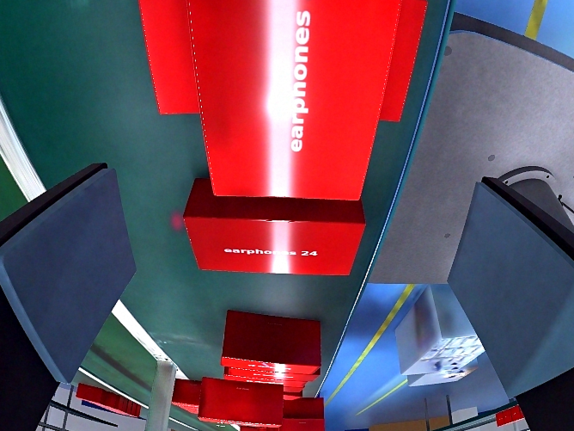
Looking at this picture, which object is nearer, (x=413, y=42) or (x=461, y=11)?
(x=413, y=42)

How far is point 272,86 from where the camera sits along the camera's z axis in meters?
0.101

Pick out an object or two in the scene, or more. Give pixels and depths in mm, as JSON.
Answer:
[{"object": "grey metal post", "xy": [166, 390], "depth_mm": 551}, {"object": "red box", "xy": [277, 336], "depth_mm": 385}]

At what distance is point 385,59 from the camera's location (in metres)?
0.093

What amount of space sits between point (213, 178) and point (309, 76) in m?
0.058

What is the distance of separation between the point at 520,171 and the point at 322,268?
409 millimetres

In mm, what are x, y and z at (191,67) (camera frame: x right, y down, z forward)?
(-43, -68, 134)

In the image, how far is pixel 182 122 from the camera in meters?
0.202

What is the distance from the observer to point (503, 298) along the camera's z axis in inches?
2.08

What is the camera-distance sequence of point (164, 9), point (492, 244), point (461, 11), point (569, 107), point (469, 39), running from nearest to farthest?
1. point (492, 244)
2. point (164, 9)
3. point (469, 39)
4. point (569, 107)
5. point (461, 11)

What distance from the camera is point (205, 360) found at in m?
0.573

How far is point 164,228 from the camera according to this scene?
0.925 ft

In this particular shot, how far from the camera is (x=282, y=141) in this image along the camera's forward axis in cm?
11.8

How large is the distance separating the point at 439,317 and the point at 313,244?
4.596 ft

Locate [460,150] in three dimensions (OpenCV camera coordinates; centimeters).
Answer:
(25.1, -9.5, 42.4)

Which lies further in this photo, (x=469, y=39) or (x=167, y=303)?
(x=167, y=303)

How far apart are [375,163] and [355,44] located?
142mm

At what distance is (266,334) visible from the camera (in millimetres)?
384
